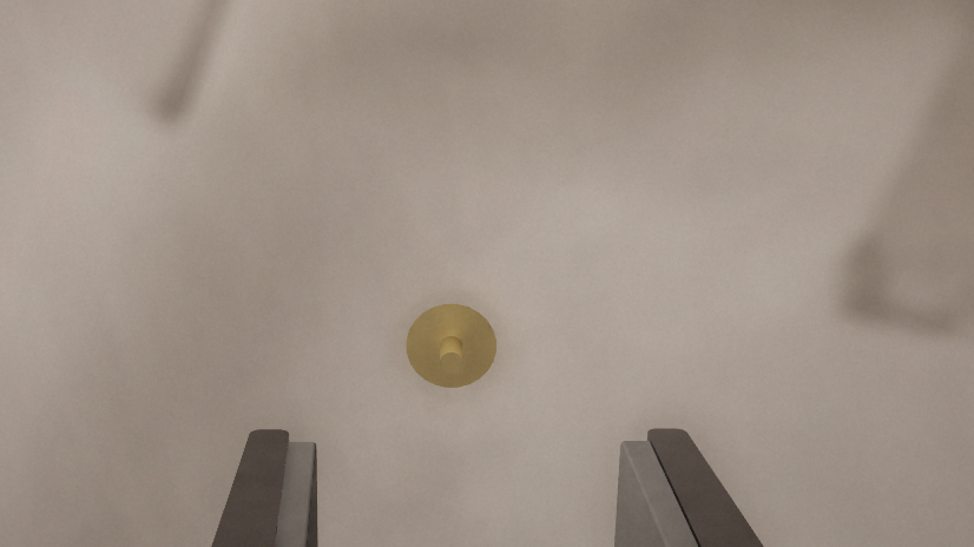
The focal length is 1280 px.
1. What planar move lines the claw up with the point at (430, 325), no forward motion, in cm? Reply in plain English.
Shift 0.3 cm left and 1.1 cm up.
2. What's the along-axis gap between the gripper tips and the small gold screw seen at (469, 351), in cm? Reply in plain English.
It's 2.9 cm.
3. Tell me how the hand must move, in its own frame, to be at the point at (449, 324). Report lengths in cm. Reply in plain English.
The move is 0.0 cm left, 1.1 cm up and 2.9 cm forward.
